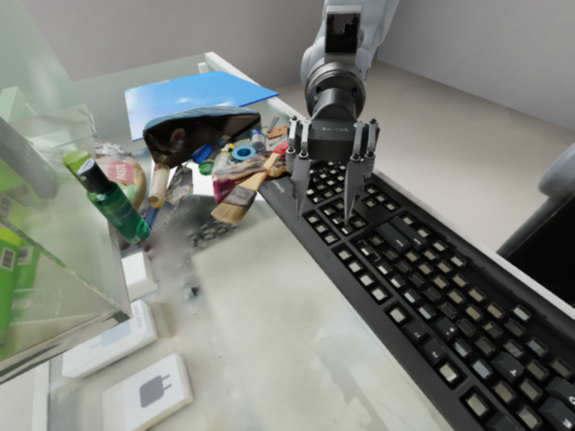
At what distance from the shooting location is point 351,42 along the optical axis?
29.1 centimetres

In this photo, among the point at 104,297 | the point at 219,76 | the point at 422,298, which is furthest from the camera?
the point at 219,76

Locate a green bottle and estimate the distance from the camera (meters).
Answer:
(111, 197), 0.283 meters

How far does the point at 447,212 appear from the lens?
1.599 m

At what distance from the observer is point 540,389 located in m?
0.210

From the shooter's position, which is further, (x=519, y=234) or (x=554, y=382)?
(x=519, y=234)

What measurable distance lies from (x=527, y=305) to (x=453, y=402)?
0.425ft

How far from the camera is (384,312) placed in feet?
0.821

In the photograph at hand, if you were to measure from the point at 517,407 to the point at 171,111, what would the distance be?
71.2 centimetres

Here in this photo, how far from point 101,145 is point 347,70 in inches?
17.95

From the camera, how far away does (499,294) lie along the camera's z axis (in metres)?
0.264

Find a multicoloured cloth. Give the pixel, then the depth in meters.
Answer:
(228, 178), 0.394 meters

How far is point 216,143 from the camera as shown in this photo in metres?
0.456

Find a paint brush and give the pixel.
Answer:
(225,210)

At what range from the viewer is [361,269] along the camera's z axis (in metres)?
0.286

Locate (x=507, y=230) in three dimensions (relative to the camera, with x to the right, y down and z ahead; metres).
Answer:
(1.284, 0.087, 1.489)

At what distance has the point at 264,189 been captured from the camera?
377 millimetres

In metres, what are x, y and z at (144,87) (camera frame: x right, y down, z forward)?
(-0.389, -0.347, 0.691)

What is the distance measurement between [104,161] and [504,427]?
1.867 ft

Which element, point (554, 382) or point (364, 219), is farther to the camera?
point (364, 219)
